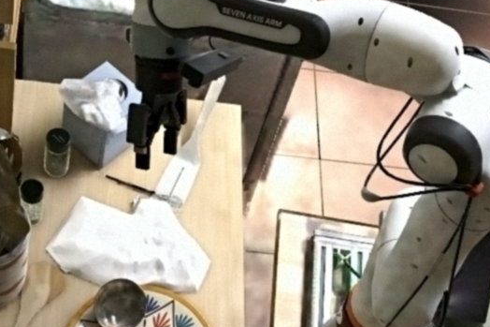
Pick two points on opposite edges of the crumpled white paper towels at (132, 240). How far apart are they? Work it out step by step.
Physical size ≈ 26.5 cm
Edges: (56, 233), (199, 247)
Apparent size = √((199 − 56)² + (247 − 233)²) = 144 px
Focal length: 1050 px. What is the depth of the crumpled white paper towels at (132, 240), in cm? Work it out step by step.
Depth = focal length × physical size / apparent size = 1050 × 26.5 / 144 = 193.2 cm
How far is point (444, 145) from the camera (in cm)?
134.3
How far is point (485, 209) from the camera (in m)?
1.464
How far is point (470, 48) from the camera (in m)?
1.421
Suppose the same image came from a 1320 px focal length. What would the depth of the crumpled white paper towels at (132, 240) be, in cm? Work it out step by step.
Depth = focal length × physical size / apparent size = 1320 × 26.5 / 144 = 242.9 cm
